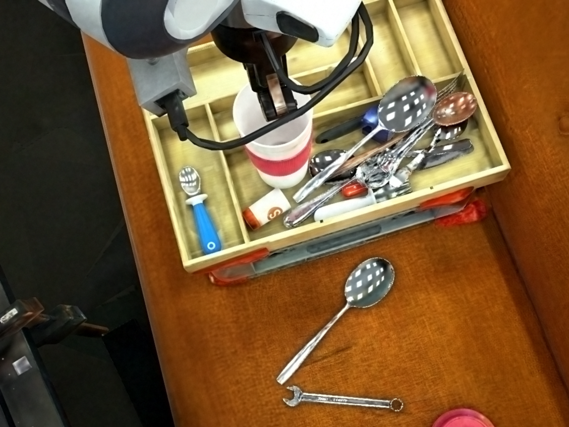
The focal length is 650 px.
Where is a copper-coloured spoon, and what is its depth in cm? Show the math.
Pixel: (446, 112)
Endpoints: (434, 119), (476, 98)
Apparent span = √((476 − 434)² + (119 − 98)²) = 47 px
Real span ≈ 6.2 cm
Depth = focal length × real span / apparent span = 650 × 6.2 / 47 = 85.7 cm
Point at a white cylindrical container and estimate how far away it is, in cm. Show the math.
Pixel: (270, 201)
Endpoints: (246, 222), (284, 196)
Apparent span = √((284 − 246)² + (222 − 196)²) = 46 px
Real span ≈ 6.0 cm
Depth = focal length × real span / apparent span = 650 × 6.0 / 46 = 84.8 cm
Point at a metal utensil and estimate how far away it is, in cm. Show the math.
Pixel: (399, 110)
Endpoints: (295, 201), (432, 81)
Apparent span = √((432 − 295)² + (201 − 81)²) = 182 px
Real span ≈ 23.7 cm
Depth = focal length × real span / apparent span = 650 × 23.7 / 182 = 84.6 cm
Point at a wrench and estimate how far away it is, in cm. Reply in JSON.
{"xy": [313, 397], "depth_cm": 91.8}
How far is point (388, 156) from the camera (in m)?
0.866
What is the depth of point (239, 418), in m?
0.926
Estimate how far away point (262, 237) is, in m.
0.865
